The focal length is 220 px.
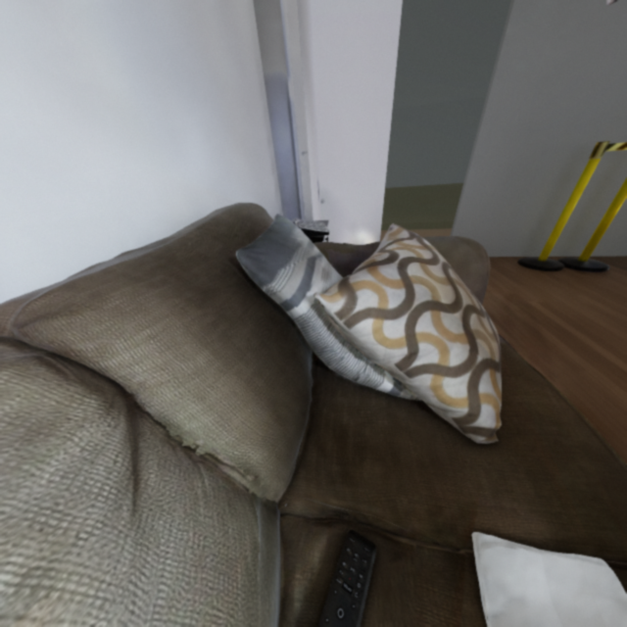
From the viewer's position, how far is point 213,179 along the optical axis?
881 mm

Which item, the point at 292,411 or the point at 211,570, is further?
the point at 292,411

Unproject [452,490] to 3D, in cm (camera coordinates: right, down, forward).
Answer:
(24.0, 30.6, 38.0)

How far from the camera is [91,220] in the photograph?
45.8cm

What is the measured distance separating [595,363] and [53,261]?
2128 mm

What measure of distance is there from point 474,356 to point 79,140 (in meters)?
0.889

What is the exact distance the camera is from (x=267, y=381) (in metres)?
0.370

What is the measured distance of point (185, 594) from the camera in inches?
7.36

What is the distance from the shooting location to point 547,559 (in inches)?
11.91

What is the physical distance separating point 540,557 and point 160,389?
561mm

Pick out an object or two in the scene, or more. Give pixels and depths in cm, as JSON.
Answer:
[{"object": "cushion", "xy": [154, 300], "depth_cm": 28.6}, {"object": "black remote control", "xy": [337, 605], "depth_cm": 28.7}]

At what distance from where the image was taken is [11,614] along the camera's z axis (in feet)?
0.386

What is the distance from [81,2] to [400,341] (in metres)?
0.929

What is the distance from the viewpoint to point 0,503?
5.38 inches

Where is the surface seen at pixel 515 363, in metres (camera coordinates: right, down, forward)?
(0.540, 0.135, 0.586)

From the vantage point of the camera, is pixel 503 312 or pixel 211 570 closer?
pixel 211 570

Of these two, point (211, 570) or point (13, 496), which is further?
point (211, 570)

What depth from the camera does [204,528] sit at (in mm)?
232
